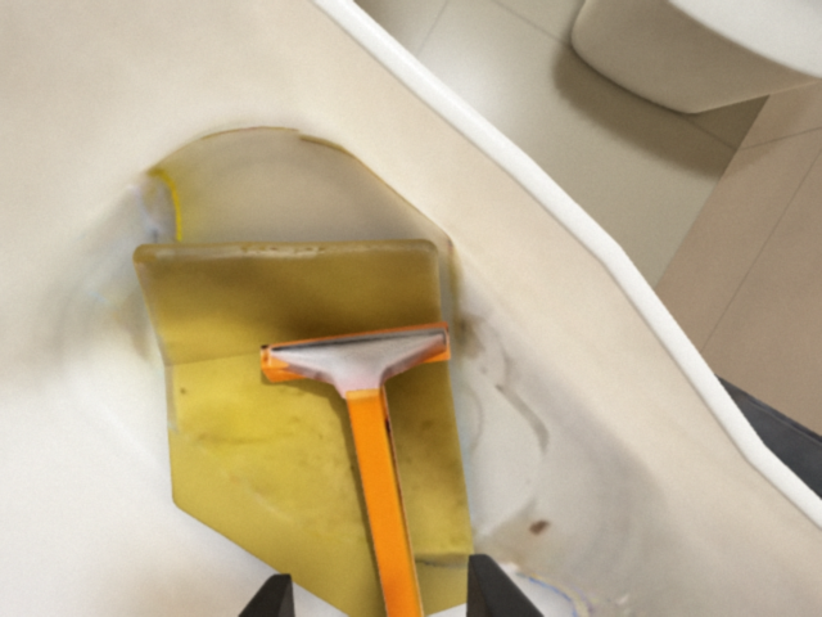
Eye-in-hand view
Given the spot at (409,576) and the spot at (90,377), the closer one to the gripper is the spot at (409,576).
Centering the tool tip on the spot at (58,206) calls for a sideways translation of 6 cm left.
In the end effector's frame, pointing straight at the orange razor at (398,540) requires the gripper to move down.
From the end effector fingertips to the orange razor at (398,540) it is 8 cm.
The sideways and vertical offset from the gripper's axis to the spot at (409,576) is 1 cm right and 5 cm down.
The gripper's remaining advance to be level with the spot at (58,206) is 6 cm.
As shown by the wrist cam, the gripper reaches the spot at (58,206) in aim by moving up.
